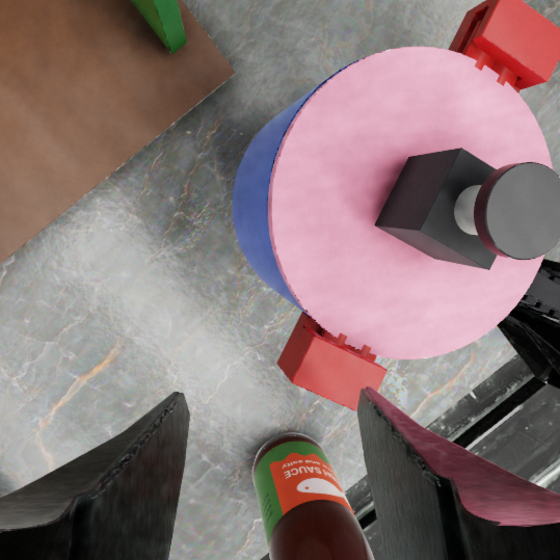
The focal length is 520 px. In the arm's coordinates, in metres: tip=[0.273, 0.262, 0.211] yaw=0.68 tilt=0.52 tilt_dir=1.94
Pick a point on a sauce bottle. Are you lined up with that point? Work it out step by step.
Sauce bottle: at (282, 468)
Where the gripper would land: (219, 257)
Error right in the picture: about 0.026 m
Error up in the picture: about -0.122 m
Picture right, in the arm's axes = (cos(yaw), sin(yaw)) = (cos(0.68), sin(0.68)) = (0.778, 0.629)
Picture up, in the arm's axes = (-sin(yaw), cos(yaw)) = (-0.629, 0.778)
Move = error right * picture right + error up * picture up = 0.026 * (0.778, 0.629) + (-0.122) * (-0.629, 0.778) = (0.097, -0.079) m
New position = tip + move = (0.273, 0.262) + (0.097, -0.079) = (0.370, 0.183) m
Length of the move = sqrt(0.097^2 + (-0.079)^2) = 0.125 m
Lined up (within 0.02 m)? 0.125 >= 0.02, so no
